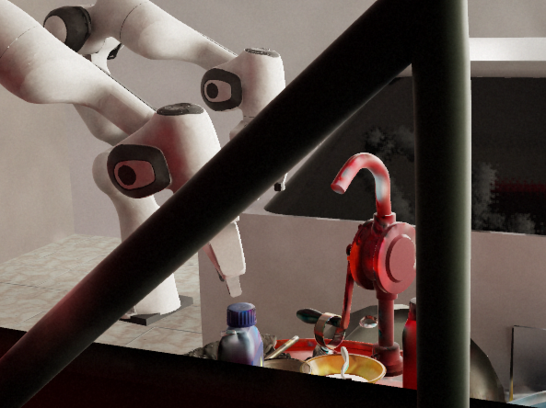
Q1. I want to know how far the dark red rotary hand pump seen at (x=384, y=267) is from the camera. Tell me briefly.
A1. Looks like 1.68 metres.

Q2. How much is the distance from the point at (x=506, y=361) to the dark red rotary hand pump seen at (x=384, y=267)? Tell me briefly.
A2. Straight line: 1.29 metres.

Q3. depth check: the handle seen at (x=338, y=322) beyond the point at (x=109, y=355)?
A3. Yes

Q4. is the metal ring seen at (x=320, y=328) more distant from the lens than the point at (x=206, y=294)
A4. No

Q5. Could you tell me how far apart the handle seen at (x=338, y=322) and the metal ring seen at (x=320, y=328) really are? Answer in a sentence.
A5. My estimate is 0.04 metres.

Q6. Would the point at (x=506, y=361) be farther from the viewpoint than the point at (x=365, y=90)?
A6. Yes

